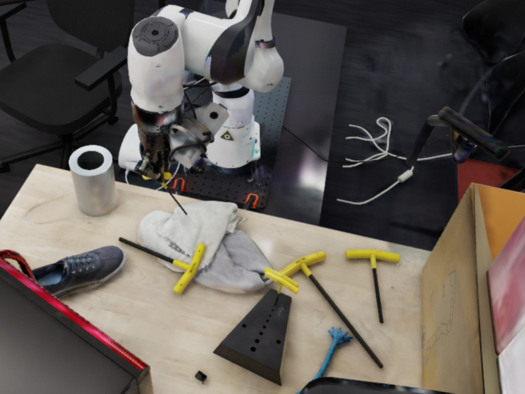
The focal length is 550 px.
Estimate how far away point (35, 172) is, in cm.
147.5
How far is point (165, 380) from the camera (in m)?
1.117
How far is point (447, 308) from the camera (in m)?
1.067
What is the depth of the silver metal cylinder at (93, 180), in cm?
137.5
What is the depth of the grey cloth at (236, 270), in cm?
126.8
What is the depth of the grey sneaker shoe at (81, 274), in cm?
125.3
